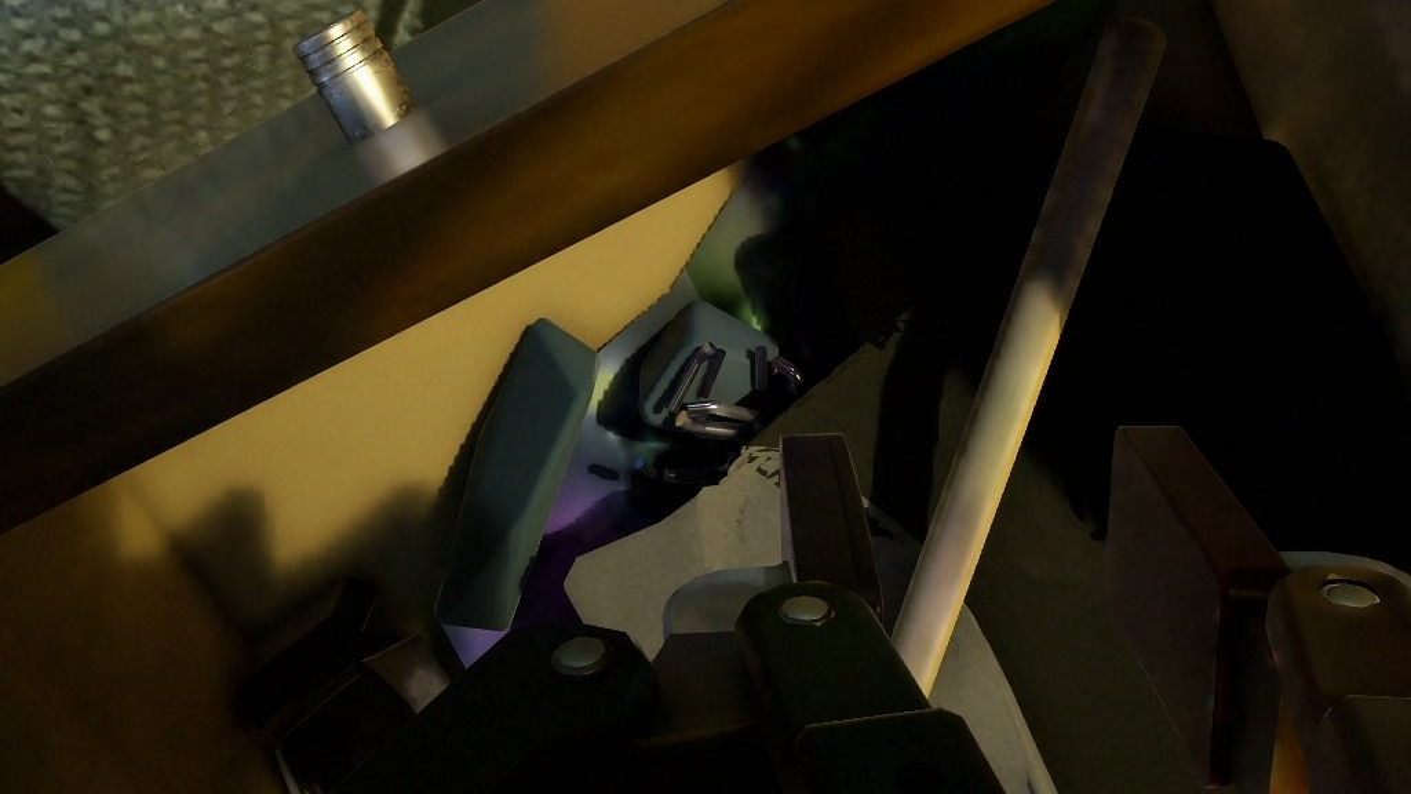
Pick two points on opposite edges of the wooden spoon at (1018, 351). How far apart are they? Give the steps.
True size ≈ 1.1 cm
Endpoints: (995, 343), (1049, 363)
Apparent size = √((1049 - 995)² + (363 - 343)²) = 58 px
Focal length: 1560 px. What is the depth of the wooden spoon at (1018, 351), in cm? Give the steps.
Depth = focal length · true size / apparent size = 1560 · 1.1 / 58 = 29.6 cm
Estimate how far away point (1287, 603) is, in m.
0.12
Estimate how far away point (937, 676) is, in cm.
32.2
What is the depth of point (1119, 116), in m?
0.28
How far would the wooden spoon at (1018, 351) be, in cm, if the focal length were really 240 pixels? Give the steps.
Depth = focal length · true size / apparent size = 240 · 1.1 / 58 = 4.6 cm
